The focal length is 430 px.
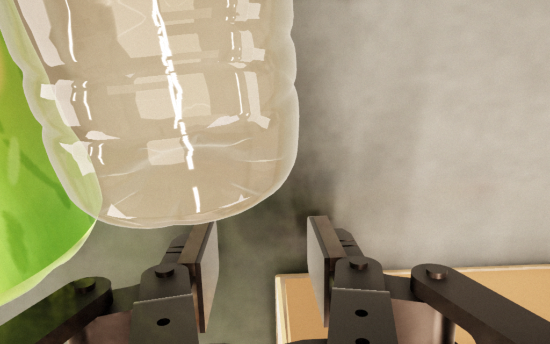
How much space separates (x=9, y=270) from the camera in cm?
9.8

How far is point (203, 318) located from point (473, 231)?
115 millimetres

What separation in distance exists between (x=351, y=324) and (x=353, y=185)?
8.7 centimetres

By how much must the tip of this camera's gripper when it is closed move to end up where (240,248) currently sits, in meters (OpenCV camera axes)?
(-0.010, 0.003, 0.021)

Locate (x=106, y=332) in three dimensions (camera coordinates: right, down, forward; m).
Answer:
(-0.040, 0.038, 0.103)

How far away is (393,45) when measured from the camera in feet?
0.449

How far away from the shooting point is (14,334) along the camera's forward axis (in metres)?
0.087

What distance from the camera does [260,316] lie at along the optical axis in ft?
0.628

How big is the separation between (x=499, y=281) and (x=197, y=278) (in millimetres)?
128

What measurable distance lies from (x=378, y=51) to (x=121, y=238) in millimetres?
117

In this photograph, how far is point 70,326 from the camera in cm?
9.2

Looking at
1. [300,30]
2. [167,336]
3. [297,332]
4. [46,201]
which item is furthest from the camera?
[297,332]

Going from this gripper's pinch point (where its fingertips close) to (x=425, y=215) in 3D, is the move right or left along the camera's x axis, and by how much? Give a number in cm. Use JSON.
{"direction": "right", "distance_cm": 6.4}

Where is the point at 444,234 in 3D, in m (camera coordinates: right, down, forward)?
(0.069, 0.025, 0.174)

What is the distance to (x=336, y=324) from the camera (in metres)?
0.079

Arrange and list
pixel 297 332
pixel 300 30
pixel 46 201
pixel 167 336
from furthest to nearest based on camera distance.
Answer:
pixel 297 332
pixel 300 30
pixel 46 201
pixel 167 336

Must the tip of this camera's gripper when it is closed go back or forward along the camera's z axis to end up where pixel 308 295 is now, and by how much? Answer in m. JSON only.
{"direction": "forward", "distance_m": 0.019}

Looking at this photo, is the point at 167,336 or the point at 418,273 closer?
the point at 167,336

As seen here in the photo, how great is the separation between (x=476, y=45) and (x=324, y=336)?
0.363 feet

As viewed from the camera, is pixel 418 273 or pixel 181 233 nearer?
pixel 418 273

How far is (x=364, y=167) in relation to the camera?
15.8 cm

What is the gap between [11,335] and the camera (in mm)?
87

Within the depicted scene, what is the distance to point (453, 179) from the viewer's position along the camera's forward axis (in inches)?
6.37

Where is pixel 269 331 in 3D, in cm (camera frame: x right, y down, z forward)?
(-0.2, 7.3, 19.6)

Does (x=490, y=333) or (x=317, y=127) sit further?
(x=317, y=127)

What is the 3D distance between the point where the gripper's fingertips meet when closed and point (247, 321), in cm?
5.8

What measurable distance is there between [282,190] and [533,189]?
0.097m
